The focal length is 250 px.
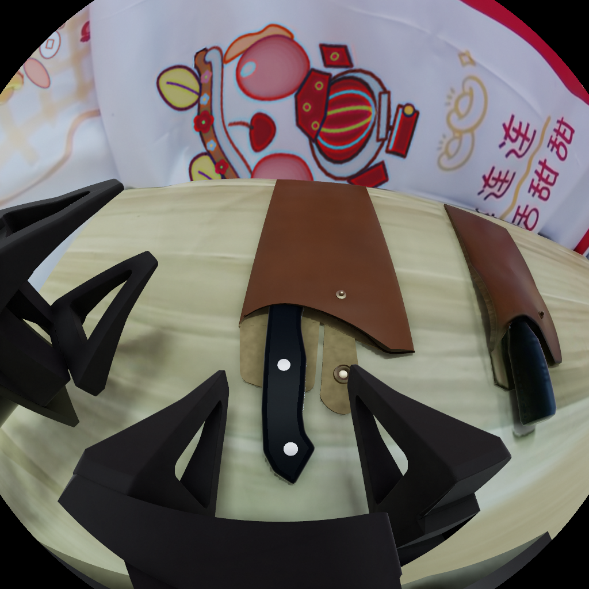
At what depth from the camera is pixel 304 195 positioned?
0.850 ft

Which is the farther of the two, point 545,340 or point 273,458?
point 545,340

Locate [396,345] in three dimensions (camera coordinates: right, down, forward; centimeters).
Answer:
(6.6, 3.3, 14.7)

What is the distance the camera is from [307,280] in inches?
6.91

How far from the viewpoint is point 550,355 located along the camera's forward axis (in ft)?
0.44

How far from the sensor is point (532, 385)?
0.351 feet

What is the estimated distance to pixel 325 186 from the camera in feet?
0.91

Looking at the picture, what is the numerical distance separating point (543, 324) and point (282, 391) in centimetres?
23.5

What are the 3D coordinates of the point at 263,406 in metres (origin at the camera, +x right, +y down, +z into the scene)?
(-0.017, 0.062, 0.124)

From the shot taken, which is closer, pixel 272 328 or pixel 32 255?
pixel 32 255

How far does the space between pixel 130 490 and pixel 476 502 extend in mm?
85

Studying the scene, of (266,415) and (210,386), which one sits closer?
(210,386)

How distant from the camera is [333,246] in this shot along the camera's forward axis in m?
0.20

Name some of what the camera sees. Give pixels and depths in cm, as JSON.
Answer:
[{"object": "brown leather blade guard", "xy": [297, 259], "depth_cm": 19.0}, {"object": "cleaver", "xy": [279, 381], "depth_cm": 13.3}]

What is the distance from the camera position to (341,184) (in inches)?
11.31

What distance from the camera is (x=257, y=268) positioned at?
0.622ft

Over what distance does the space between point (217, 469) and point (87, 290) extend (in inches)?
4.60

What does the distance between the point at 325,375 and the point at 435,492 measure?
10.8cm
